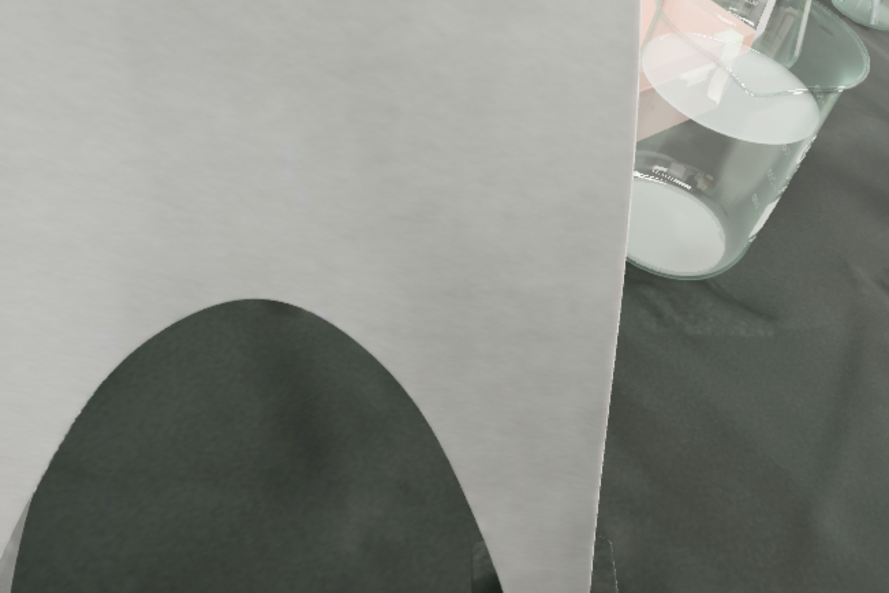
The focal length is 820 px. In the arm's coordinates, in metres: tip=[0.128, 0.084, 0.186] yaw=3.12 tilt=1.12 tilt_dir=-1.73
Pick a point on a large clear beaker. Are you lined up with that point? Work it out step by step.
Large clear beaker: pixel (759, 53)
Spot straight below the gripper: below the image
Gap right in the image ≈ 0.124 m
Gap up in the image ≈ 0.256 m
Image right, in the arm's axes = (cos(yaw), sin(yaw)) = (cos(3.12), sin(3.12)) = (-1.000, 0.022)
Image up, in the arm's axes = (-sin(yaw), cos(yaw)) = (-0.022, -1.000)
Move = gap right * image right + gap up * image up = 0.124 * (-1.000, 0.022) + 0.256 * (-0.022, -1.000) = (-0.130, -0.253) m
New position = tip + move = (0.128, 0.084) + (-0.130, -0.253) = (-0.002, -0.169) m
Length of the move = sqrt((-0.130)^2 + (-0.253)^2) = 0.284 m
Lined up (within 0.02 m)? 0.284 >= 0.02, so no
